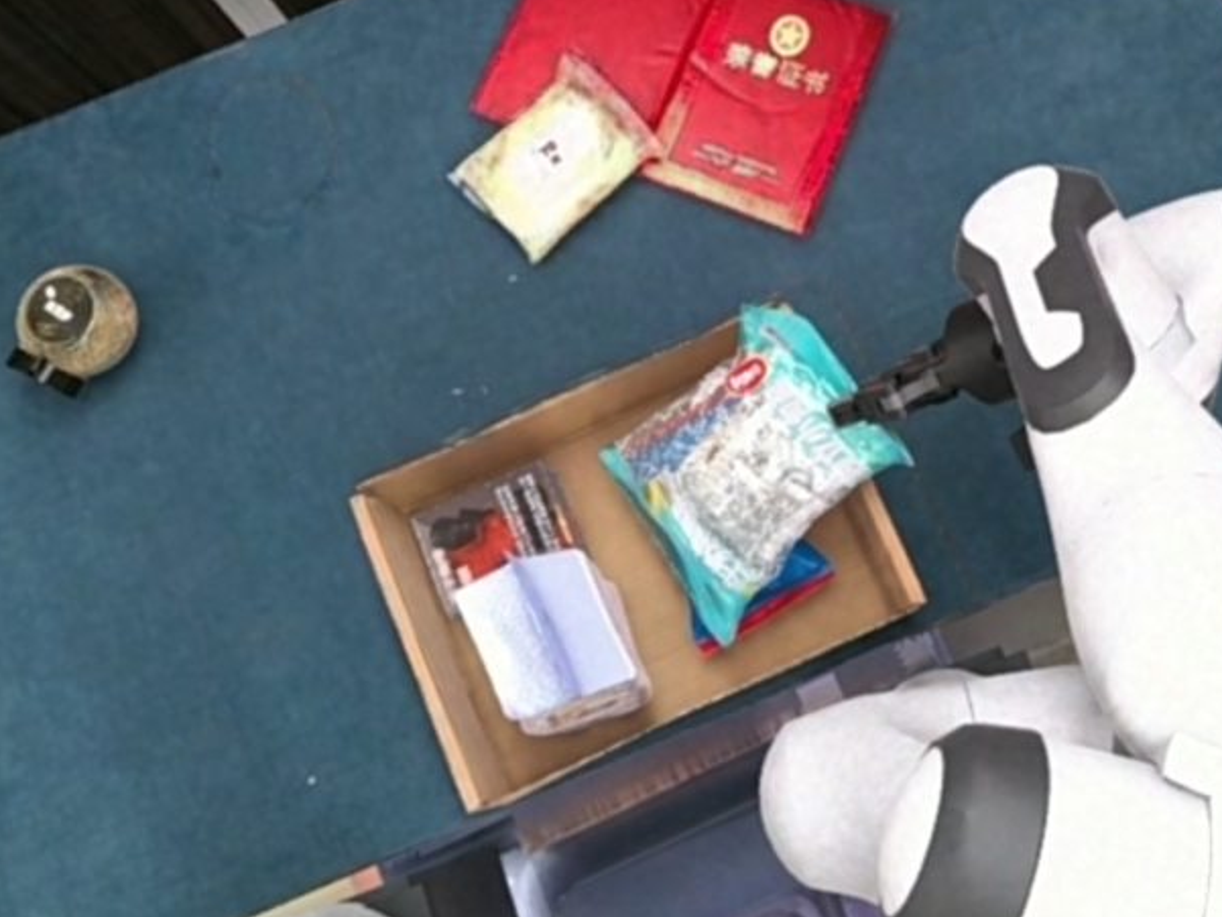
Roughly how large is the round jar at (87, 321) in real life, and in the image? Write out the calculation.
Physical span ≈ 9.3 cm
Opposite edges: (26, 291), (132, 344)
Span in the image = √((132 − 26)² + (344 − 291)²) = 119 px
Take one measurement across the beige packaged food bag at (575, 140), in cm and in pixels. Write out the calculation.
Physical span ≈ 15.0 cm
Opposite edges: (497, 219), (620, 96)
Span in the image = √((620 − 497)² + (219 − 96)²) = 174 px
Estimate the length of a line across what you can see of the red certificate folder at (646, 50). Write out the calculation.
Physical span ≈ 31.3 cm
Opposite edges: (520, 2), (847, 127)
Span in the image = √((847 − 520)² + (127 − 2)²) = 350 px
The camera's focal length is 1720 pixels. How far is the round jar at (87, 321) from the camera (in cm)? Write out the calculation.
Distance from the camera = focal length × physical span / span in the image = 1720 × 9.3 / 119 = 134.4 cm
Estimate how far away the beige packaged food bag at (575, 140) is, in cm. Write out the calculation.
Distance from the camera = focal length × physical span / span in the image = 1720 × 15.0 / 174 = 148.3 cm
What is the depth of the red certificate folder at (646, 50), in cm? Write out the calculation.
Distance from the camera = focal length × physical span / span in the image = 1720 × 31.3 / 350 = 153.8 cm
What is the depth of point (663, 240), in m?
1.467
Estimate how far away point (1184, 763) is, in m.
0.670
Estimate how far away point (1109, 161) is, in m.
1.463
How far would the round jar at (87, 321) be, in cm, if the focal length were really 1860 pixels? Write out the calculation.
Distance from the camera = focal length × physical span / span in the image = 1860 × 9.3 / 119 = 145.4 cm
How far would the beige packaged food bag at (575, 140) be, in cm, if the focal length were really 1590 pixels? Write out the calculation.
Distance from the camera = focal length × physical span / span in the image = 1590 × 15.0 / 174 = 137.1 cm
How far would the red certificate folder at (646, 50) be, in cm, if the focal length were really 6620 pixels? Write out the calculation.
Distance from the camera = focal length × physical span / span in the image = 6620 × 31.3 / 350 = 592.0 cm
